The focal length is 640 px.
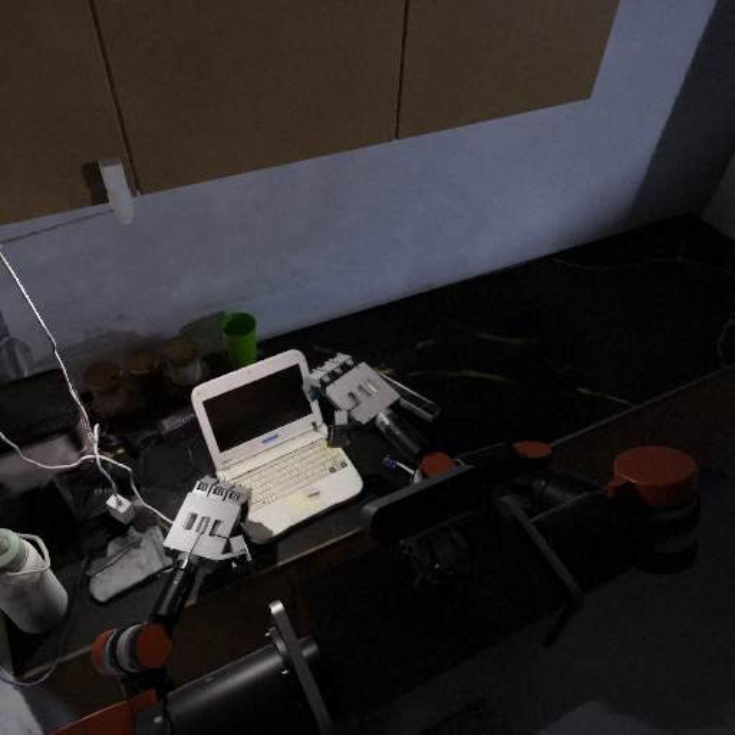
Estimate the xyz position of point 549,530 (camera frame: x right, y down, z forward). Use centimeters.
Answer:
(27.0, 24.3, 95.1)

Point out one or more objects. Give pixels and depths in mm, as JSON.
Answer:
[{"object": "white laptop", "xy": [251, 425], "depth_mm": 1421}, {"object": "jar", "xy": [115, 401], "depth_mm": 1505}, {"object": "grey cloth", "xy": [138, 564], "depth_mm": 1265}]

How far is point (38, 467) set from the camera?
1.131 metres

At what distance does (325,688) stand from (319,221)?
3.455ft

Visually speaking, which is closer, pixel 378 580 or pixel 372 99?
pixel 378 580

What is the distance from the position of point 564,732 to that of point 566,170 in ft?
5.449

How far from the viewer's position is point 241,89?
0.911 meters

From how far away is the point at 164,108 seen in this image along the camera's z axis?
0.879 metres

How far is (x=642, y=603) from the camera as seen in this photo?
220.3 cm

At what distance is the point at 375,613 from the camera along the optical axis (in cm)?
80.6

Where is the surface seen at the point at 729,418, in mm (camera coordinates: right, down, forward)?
(1240, 174, 2185)

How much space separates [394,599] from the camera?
2.690 ft

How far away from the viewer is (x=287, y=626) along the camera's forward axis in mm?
809

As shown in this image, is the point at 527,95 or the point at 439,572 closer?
the point at 439,572

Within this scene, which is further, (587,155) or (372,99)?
(587,155)

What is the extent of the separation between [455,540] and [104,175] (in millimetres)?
672

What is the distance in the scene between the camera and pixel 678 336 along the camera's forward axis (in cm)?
180.6

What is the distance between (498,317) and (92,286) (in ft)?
3.508
